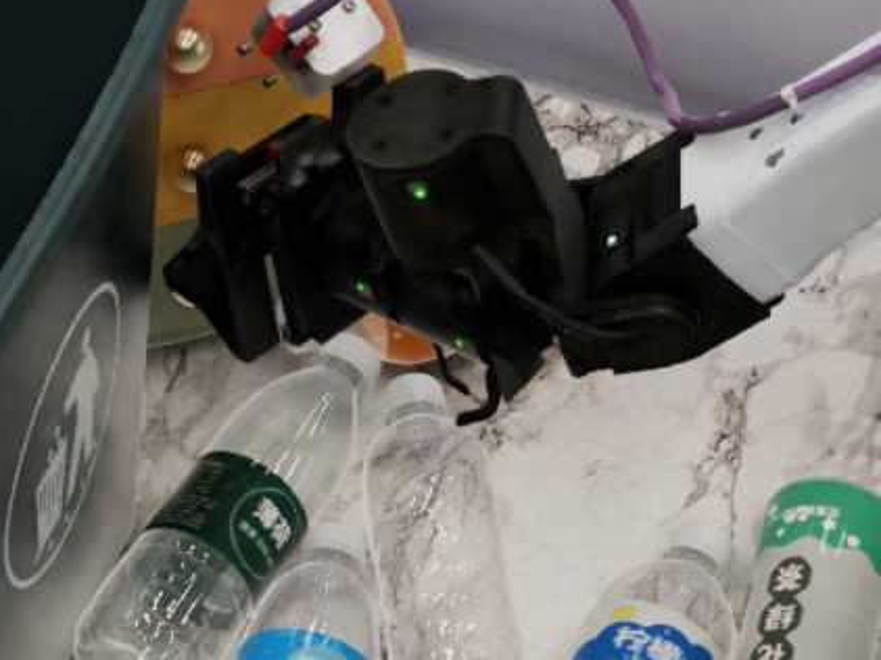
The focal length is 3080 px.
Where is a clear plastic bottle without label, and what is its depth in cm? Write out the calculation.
Position in the image: (454, 617)
Edges: (377, 589), (507, 570)
Apparent size = √((507 - 377)² + (589 - 570)²) = 131 px
Real size ≈ 6.0 cm
Distance from the camera = focal length · real size / apparent size = 3080 · 6.0 / 131 = 141.1 cm
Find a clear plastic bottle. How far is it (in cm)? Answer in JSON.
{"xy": [675, 608], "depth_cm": 136.0}
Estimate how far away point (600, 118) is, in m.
1.684
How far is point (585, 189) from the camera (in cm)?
128.1
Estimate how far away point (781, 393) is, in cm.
154.2
